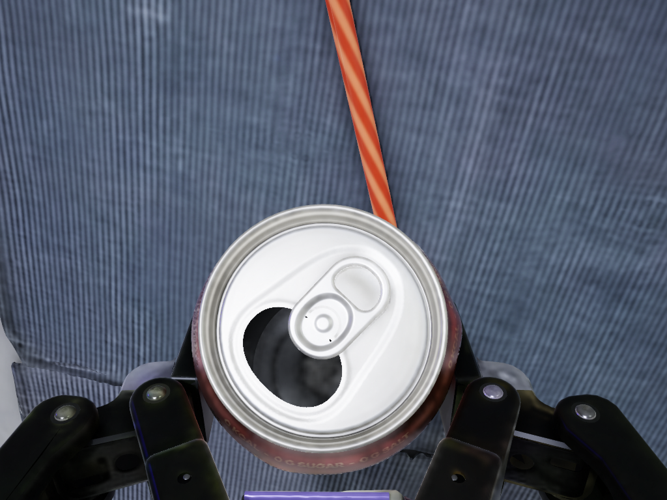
1. Determine the axial distance between the fingertips and the red straw at pixel (354, 60).
Roughly 7.3 centimeters
2. Gripper aimed at the red straw at pixel (354, 60), within 3 centimeters? Yes or no?
No
